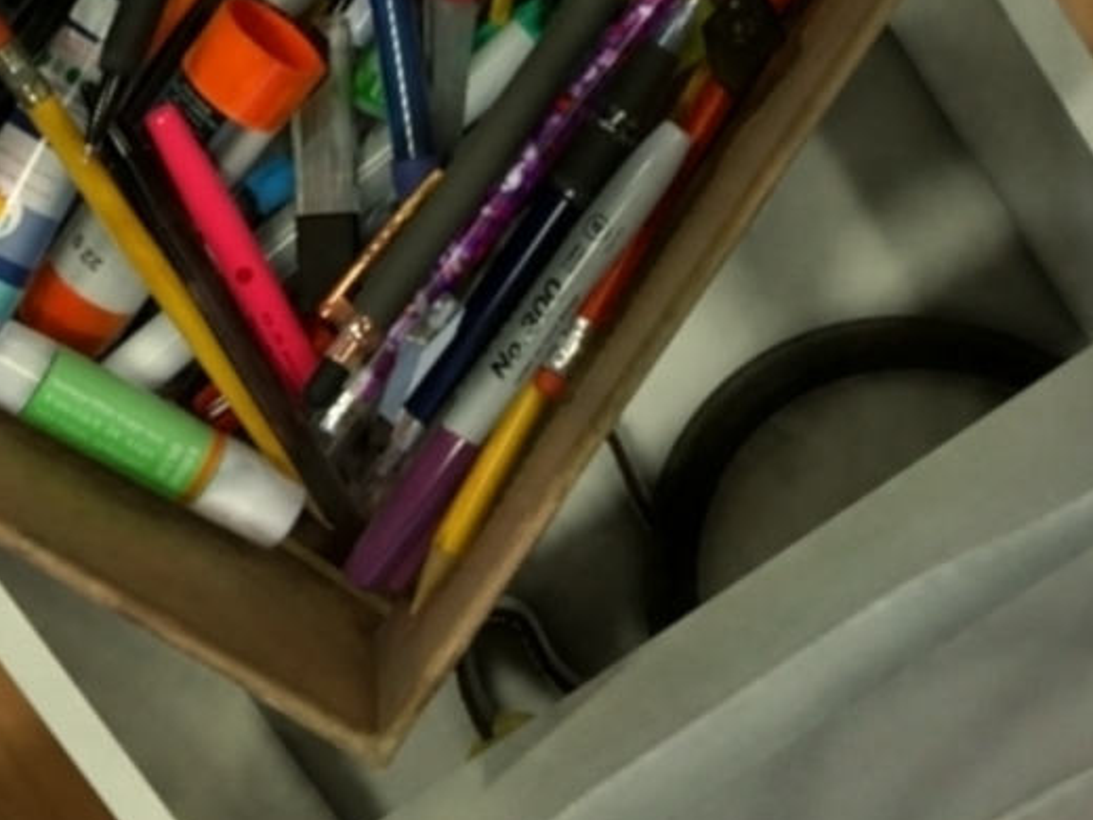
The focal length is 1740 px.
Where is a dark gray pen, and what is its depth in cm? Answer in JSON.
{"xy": [539, 74], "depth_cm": 39.2}
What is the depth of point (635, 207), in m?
0.393
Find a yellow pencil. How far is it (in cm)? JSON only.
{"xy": [3, 43], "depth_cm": 36.2}
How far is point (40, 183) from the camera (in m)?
0.398
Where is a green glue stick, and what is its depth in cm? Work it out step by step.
Pixel: (213, 482)
Opposite edges: (86, 405), (295, 518)
Size in the image = √((295 − 86)² + (518 − 405)²) = 238 px
Physical size ≈ 5.6 cm
Depth = focal length × physical size ÷ size in the image = 1740 × 5.6 ÷ 238 = 40.9 cm
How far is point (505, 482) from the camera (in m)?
0.420
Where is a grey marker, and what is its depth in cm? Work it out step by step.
Pixel: (444, 455)
Opposite edges: (363, 591), (674, 125)
Size in the image = √((674 − 363)² + (591 − 125)²) = 560 px
Physical size ≈ 13.2 cm
Depth = focal length × physical size ÷ size in the image = 1740 × 13.2 ÷ 560 = 41.0 cm
